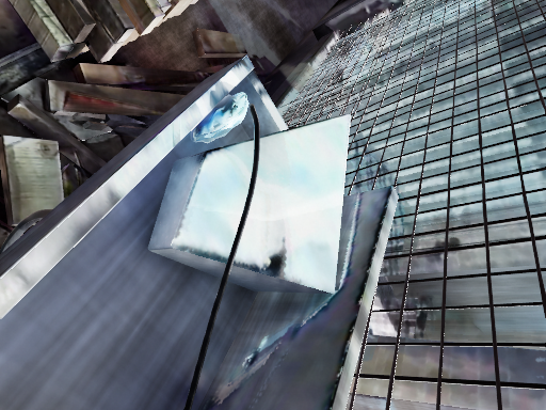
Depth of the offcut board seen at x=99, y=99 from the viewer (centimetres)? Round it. 73 centimetres
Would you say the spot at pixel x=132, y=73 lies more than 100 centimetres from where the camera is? No
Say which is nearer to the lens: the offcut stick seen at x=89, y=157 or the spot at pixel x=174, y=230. The spot at pixel x=174, y=230
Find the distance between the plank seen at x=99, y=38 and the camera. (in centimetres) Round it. 65 centimetres
